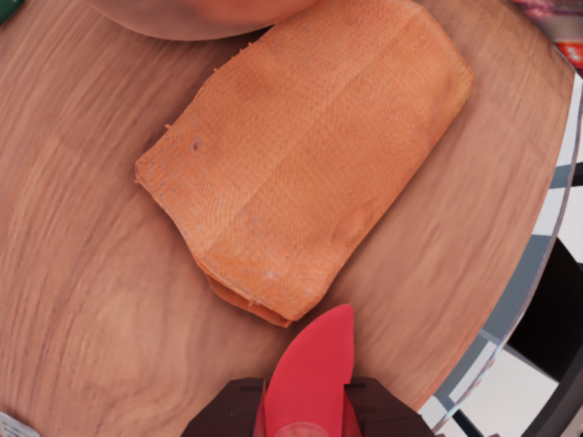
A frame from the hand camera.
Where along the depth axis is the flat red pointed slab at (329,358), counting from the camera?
It's roughly 7.7 cm from the lens.

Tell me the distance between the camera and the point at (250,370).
Roughly 8.8 cm from the viewpoint.

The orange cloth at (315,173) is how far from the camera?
Close to 7.3 cm.

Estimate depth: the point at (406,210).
Estimated at 8.8 cm.

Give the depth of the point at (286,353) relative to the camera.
About 7.8 cm.

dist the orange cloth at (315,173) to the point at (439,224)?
Looks like 4.7 cm.

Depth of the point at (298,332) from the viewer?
The camera is 8.8 cm from the point at (298,332).

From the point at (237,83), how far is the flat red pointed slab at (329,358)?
Somewhere around 8.4 cm.

